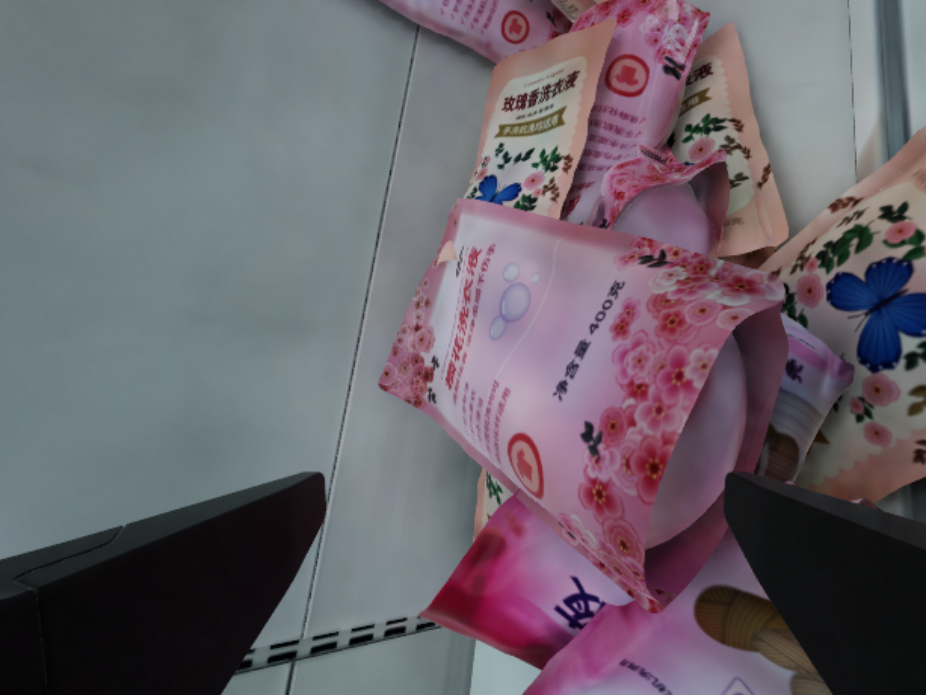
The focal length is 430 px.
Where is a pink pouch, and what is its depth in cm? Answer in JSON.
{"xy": [618, 375], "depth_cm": 13.0}
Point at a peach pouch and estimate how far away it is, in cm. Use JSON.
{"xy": [521, 145], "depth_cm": 27.9}
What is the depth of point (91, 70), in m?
0.24
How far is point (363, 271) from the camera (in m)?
0.32
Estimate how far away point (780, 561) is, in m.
0.07
